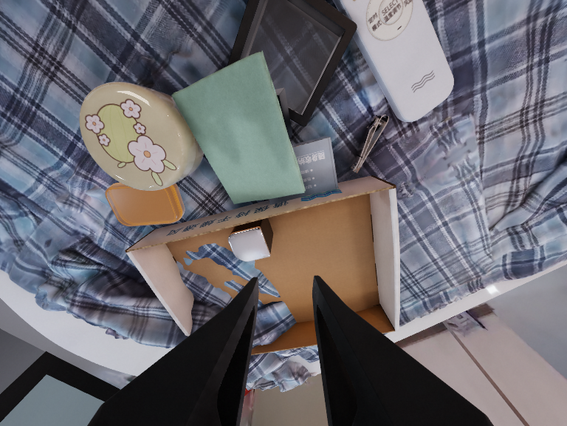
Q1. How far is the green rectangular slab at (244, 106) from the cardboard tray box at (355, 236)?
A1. 16.9 centimeters

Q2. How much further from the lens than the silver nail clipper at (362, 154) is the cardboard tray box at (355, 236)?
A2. 4.2 centimeters

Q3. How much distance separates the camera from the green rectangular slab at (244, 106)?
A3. 12.6 centimeters

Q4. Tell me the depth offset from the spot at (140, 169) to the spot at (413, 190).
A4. 5.1 centimeters

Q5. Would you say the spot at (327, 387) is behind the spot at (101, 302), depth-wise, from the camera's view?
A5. No

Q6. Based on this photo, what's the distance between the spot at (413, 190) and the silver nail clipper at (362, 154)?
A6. 7.1 centimeters

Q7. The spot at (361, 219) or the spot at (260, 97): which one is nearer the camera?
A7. The spot at (260, 97)

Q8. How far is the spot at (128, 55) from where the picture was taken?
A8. 15.0 centimeters

